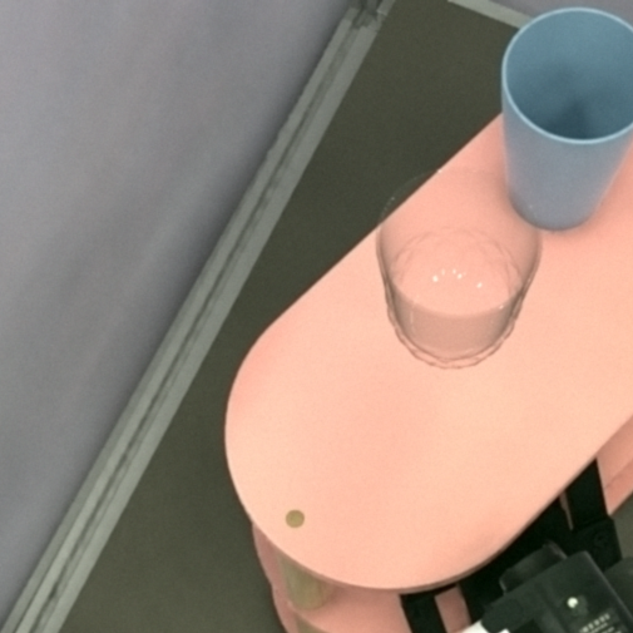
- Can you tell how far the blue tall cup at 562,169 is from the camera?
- roughly 28.7 inches
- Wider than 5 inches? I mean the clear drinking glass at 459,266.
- no
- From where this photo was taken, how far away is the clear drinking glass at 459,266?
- roughly 31.3 inches
